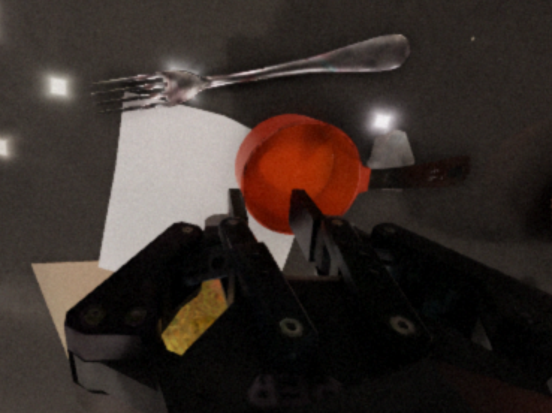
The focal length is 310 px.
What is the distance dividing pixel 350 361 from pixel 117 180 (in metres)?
0.21

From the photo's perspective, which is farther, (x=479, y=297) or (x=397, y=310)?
(x=479, y=297)

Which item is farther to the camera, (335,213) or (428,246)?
(335,213)

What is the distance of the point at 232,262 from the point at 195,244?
0.02 m

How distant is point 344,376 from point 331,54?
7.03 inches

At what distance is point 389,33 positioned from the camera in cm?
19.3

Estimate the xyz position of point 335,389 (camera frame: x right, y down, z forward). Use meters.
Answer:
(0.010, 0.036, 0.072)

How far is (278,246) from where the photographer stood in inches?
10.02

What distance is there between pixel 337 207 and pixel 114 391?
0.16 m

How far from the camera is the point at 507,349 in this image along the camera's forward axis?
99 mm

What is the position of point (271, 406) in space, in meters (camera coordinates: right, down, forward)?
(-0.002, 0.038, 0.068)

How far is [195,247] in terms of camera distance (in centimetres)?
11.4

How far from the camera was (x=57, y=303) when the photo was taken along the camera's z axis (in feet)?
0.92

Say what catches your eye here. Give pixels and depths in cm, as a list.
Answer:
- orange-red measuring cup (314, 157): 22.0 cm
- silver fork (346, 59): 19.6 cm

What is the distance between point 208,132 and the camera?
8.42 inches

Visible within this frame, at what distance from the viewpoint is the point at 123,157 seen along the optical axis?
0.719ft

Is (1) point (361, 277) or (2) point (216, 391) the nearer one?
(2) point (216, 391)

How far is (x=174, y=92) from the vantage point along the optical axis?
0.20 meters
